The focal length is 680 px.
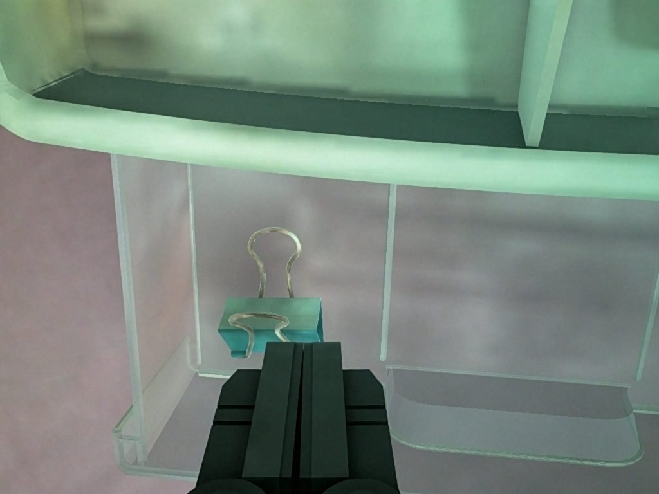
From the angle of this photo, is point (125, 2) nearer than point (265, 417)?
No

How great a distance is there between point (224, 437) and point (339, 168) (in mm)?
46

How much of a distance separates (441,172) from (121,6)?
6.6 cm

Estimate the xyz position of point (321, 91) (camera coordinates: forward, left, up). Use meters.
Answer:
(0.123, 0.001, 0.028)

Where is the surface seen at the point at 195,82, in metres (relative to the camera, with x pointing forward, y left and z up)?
(0.125, 0.025, 0.031)

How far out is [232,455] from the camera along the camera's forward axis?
100 millimetres

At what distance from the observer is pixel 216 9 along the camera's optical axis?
0.121m

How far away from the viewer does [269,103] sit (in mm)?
119

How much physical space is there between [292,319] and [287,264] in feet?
0.054

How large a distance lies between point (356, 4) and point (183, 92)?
0.113ft

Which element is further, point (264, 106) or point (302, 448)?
point (264, 106)

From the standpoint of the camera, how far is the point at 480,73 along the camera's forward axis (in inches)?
4.71

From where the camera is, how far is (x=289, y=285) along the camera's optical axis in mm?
203

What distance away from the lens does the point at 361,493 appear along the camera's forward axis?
3.32 inches

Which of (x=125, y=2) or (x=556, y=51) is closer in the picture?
(x=556, y=51)

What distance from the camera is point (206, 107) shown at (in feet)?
0.379

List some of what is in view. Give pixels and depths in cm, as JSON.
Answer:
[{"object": "teal binder clip", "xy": [291, 314], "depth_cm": 20.0}]

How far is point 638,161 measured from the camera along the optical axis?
0.345 ft
